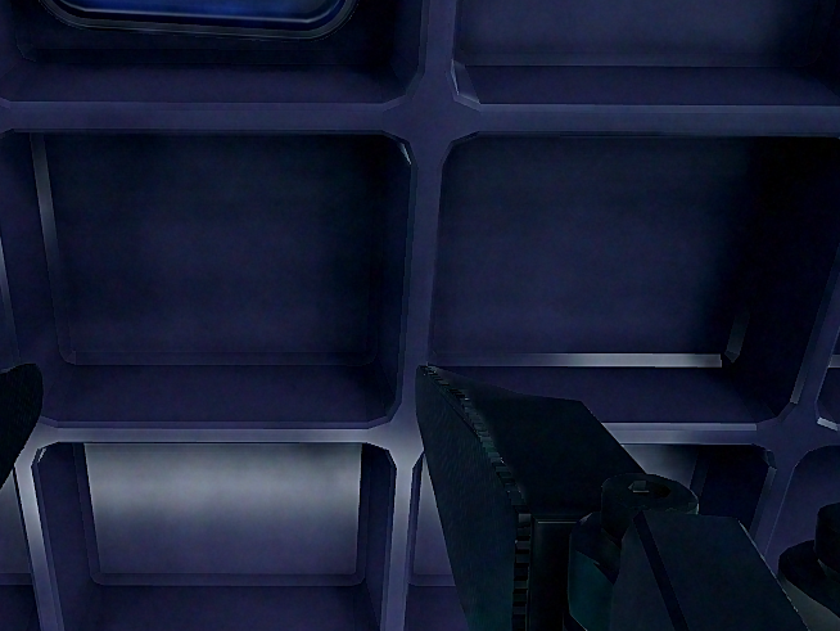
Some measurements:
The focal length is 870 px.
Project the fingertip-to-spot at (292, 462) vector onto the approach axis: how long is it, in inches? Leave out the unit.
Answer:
2.1
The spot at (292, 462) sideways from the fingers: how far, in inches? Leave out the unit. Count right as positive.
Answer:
0.3
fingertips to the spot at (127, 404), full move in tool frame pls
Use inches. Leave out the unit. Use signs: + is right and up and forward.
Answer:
-0.9, -0.6, 1.3
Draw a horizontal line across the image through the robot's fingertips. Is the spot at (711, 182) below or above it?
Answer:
above
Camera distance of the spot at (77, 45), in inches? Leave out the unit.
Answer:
5.8
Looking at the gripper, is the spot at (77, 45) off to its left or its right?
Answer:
left
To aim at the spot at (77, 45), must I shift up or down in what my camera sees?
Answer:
up
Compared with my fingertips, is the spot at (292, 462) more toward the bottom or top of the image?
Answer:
bottom
